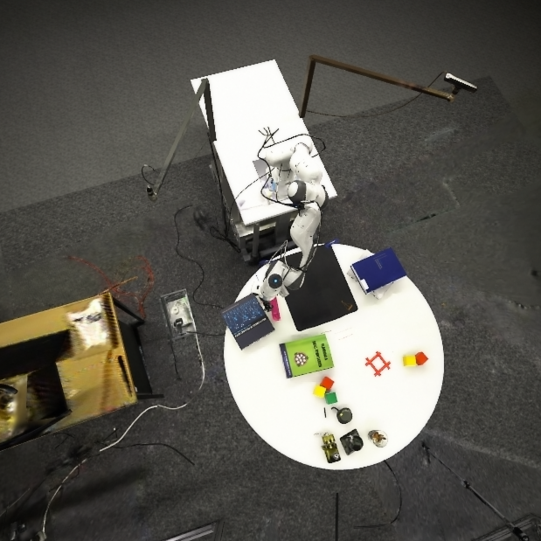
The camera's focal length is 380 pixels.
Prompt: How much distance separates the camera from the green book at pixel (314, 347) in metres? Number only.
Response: 1.98

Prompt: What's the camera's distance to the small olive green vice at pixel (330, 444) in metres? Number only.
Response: 1.85

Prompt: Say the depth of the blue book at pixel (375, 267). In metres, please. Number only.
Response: 2.11

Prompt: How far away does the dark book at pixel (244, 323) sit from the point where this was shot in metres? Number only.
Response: 2.00

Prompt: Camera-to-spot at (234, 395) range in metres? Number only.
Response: 1.94

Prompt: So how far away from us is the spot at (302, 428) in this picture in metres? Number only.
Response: 1.91

